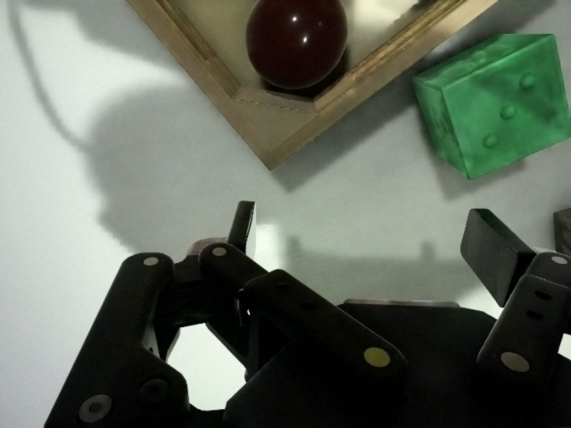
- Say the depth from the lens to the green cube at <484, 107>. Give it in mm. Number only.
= 193
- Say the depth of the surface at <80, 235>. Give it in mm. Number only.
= 288
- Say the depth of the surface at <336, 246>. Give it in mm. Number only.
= 288
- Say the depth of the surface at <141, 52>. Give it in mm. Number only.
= 233
